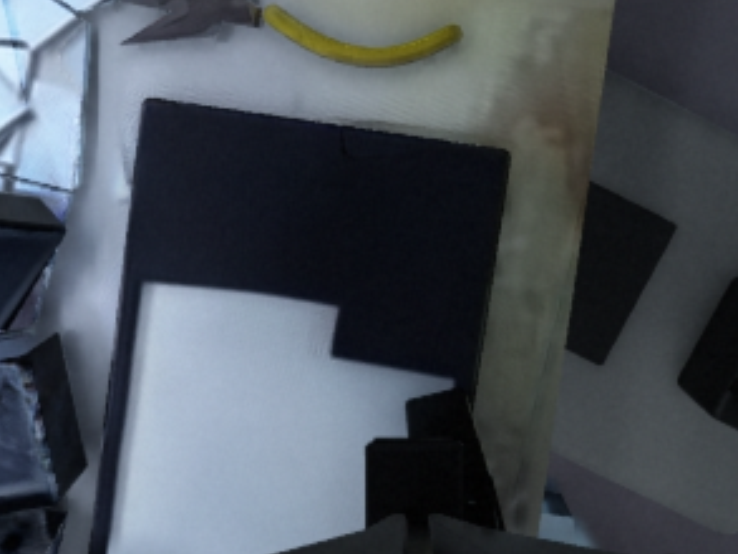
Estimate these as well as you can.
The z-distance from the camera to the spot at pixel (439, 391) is 0.23 m.
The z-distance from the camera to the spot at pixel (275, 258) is 0.21 m.
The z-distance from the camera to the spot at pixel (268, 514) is 0.24 m.
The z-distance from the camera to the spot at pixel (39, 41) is 0.19 m.
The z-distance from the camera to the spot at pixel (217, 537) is 0.25 m.
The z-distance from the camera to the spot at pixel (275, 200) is 0.21 m.
